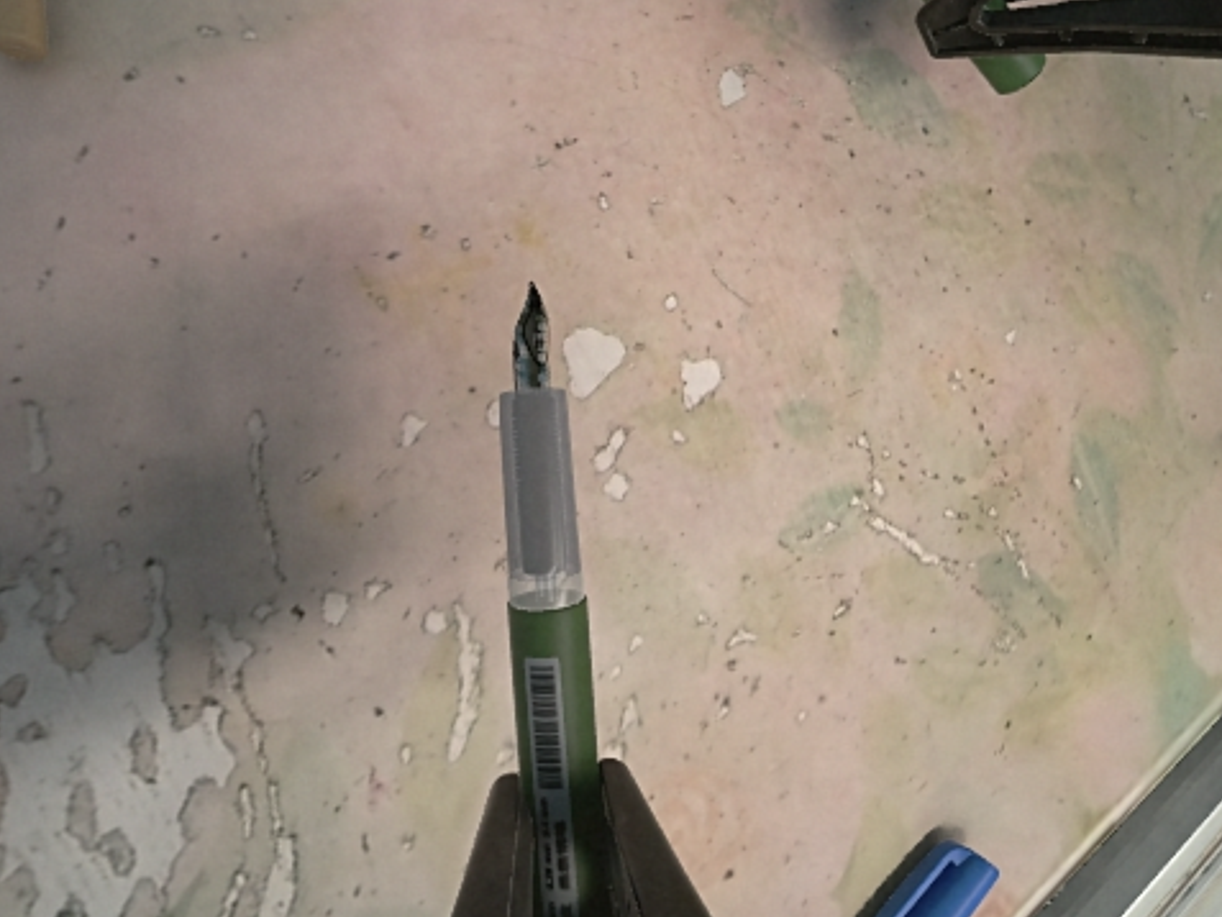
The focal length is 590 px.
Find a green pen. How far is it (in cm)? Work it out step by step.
Location: (567, 897)
Endpoints: (515, 713), (594, 708)
Span in pixels = sqrt((594 - 515)^2 + (713 - 708)^2) = 79 px
Physical span: about 1.1 cm
Depth = focal length * physical span / span in pixels = 590 * 1.1 / 79 = 8.2 cm
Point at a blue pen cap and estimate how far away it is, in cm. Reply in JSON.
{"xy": [954, 895], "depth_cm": 18.6}
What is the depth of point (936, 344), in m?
0.206
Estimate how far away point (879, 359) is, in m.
0.199
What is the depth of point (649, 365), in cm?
17.6
